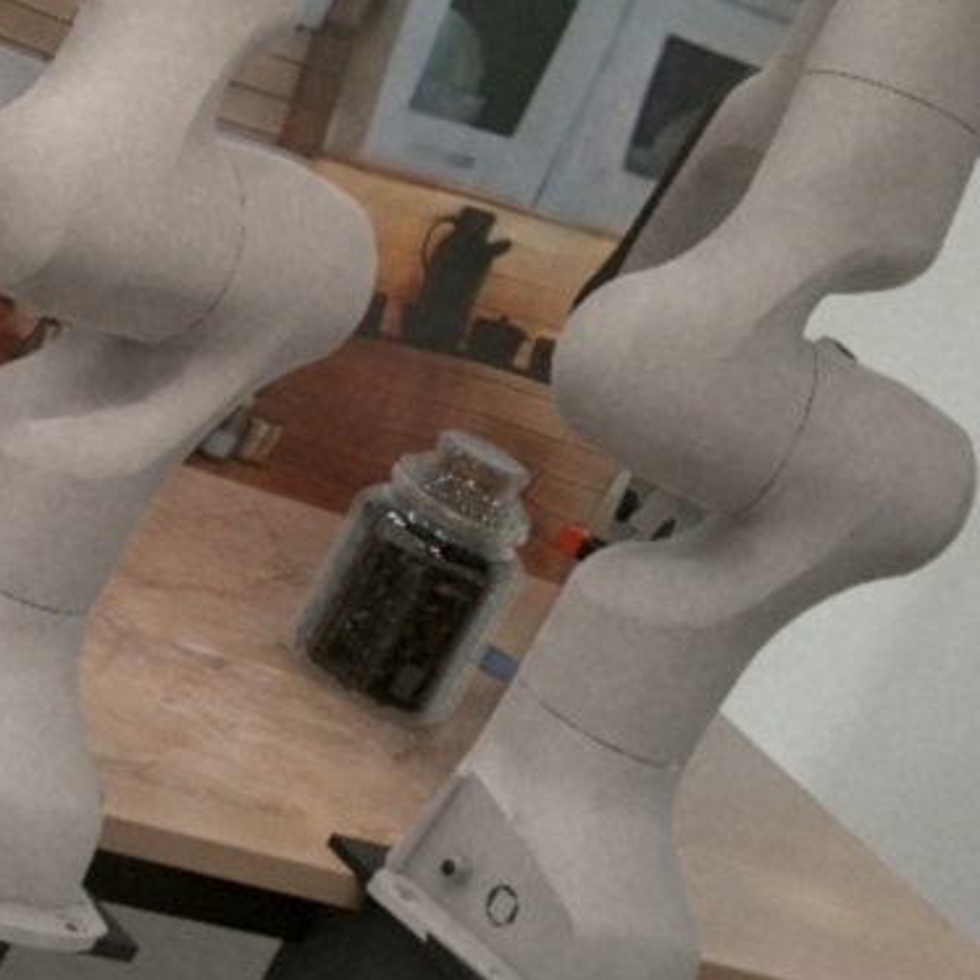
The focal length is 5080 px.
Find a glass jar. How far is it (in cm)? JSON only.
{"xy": [379, 600], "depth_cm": 319.9}
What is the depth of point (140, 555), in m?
3.30
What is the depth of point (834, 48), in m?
2.85
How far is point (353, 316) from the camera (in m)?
2.62
